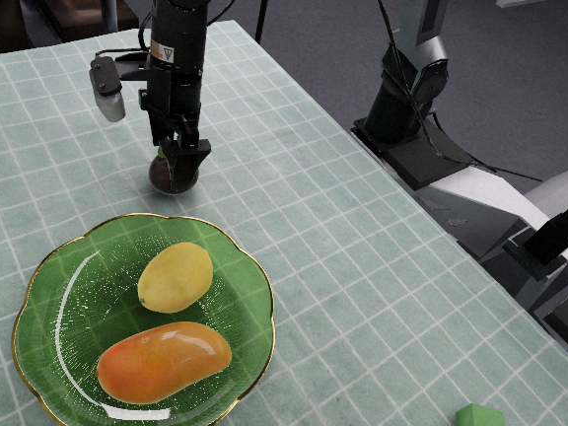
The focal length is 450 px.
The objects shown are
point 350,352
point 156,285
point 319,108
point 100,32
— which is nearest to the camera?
point 156,285

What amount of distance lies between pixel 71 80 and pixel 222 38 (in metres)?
0.303

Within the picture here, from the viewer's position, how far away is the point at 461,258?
630 millimetres

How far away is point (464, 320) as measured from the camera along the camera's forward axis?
56.4 cm

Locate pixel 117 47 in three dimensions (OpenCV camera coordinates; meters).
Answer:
(-0.290, -0.288, 0.781)

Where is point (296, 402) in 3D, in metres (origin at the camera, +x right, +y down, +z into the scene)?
(0.012, 0.190, 0.450)

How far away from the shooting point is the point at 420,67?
622 millimetres

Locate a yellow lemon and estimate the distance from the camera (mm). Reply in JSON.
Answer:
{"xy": [163, 279], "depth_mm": 438}

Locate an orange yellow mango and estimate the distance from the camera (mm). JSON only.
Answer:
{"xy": [135, 357], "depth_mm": 391}

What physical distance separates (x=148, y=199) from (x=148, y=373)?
0.255 metres

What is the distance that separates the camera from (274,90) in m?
0.798

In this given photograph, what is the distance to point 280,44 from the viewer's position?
7.823 ft

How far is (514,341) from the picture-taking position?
1.836ft

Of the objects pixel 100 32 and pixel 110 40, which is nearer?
pixel 110 40

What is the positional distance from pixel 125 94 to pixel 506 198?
64.3cm

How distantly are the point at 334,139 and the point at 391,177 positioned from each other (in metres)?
0.113

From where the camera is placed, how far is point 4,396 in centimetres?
40.2

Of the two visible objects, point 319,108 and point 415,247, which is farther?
point 319,108

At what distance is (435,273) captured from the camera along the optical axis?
60.4cm
